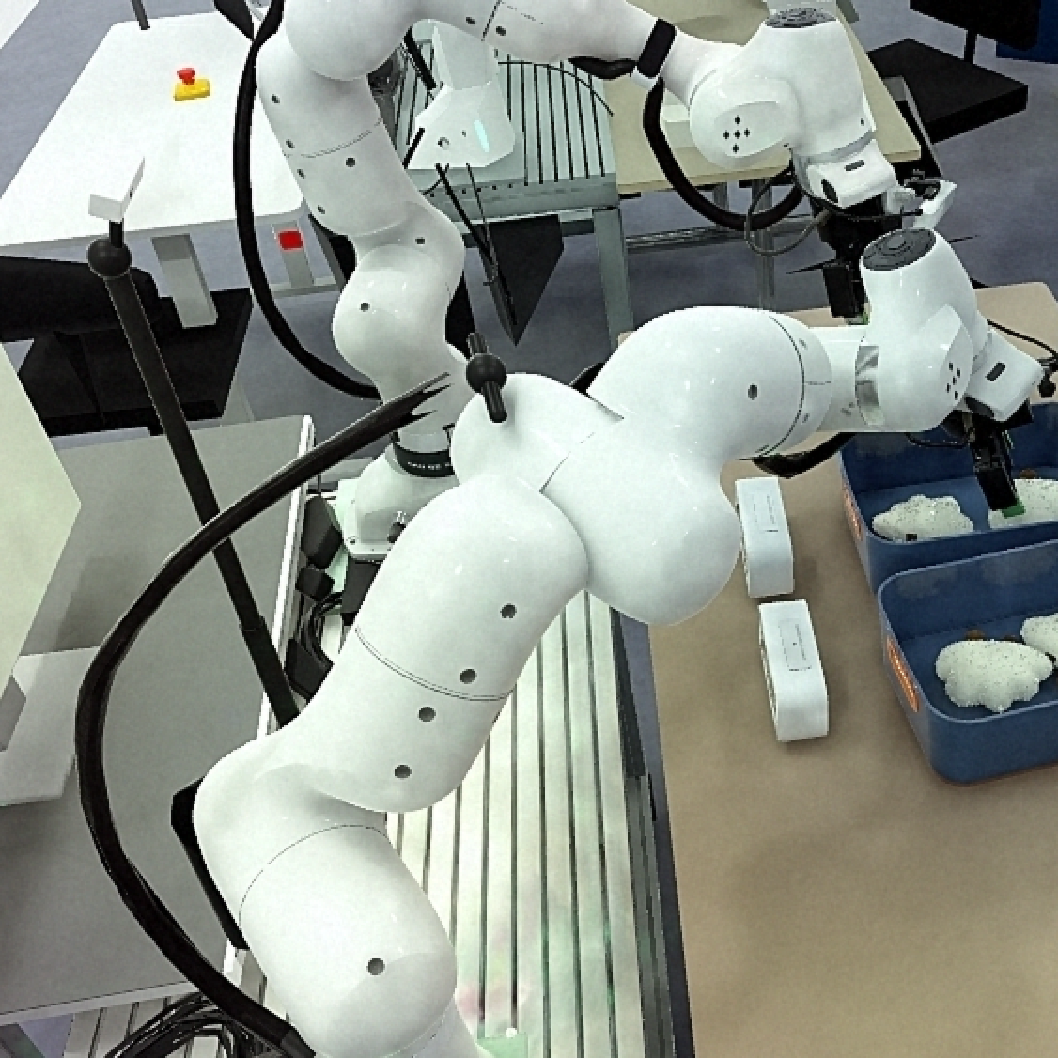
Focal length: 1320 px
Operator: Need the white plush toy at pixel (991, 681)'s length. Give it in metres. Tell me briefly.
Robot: 0.10 metres or so.
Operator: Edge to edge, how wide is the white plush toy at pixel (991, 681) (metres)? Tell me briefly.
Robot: 0.07 metres wide.
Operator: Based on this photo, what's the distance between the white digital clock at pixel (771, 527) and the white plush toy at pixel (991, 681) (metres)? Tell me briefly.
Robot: Roughly 0.29 metres in a straight line.
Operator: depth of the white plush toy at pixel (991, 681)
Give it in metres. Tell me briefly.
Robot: Estimated at 1.22 metres.
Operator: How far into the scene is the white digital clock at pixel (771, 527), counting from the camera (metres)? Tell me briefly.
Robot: I'd estimate 1.37 metres.
